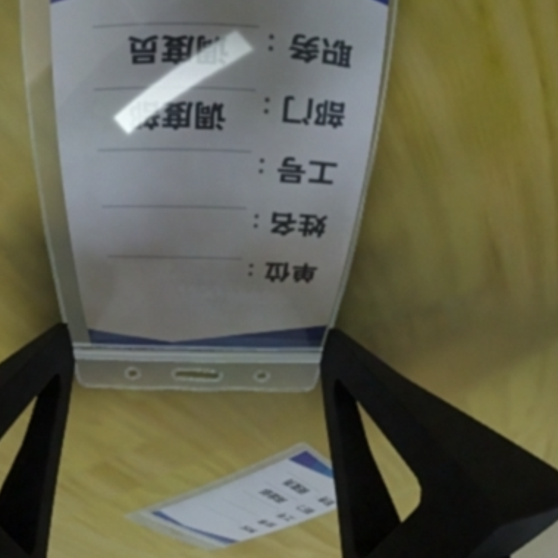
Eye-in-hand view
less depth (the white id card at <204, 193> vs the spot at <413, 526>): spot at <413, 526>
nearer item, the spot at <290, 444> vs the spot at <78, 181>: spot at <78, 181>
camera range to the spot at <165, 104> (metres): 0.08
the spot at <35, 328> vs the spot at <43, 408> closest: spot at <43, 408>
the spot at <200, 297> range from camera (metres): 0.10
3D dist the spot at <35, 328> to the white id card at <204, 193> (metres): 0.08
